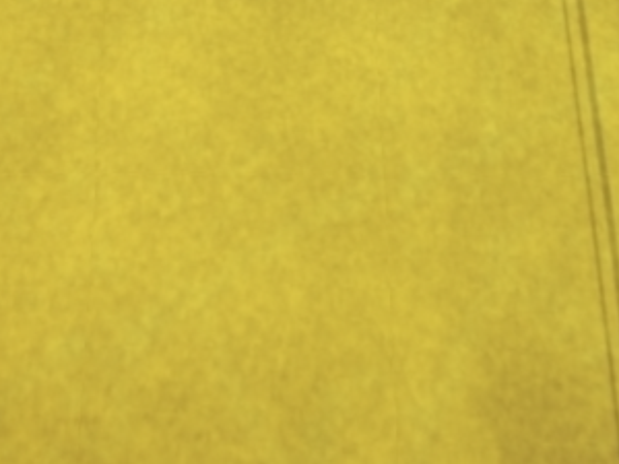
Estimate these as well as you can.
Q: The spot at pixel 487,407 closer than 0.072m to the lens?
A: no
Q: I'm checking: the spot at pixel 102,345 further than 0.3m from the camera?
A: no
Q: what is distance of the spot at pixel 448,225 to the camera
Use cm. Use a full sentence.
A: The range from the camera to the spot at pixel 448,225 is 17.6cm.
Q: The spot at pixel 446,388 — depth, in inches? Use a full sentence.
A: In this image, the depth of the spot at pixel 446,388 is roughly 6.5in.
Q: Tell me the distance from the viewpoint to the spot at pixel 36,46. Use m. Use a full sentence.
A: The distance between the lens and the spot at pixel 36,46 is 0.179m.
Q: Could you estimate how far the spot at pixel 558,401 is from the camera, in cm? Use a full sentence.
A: Seen from the camera, the spot at pixel 558,401 lies at a depth of 16.7cm.
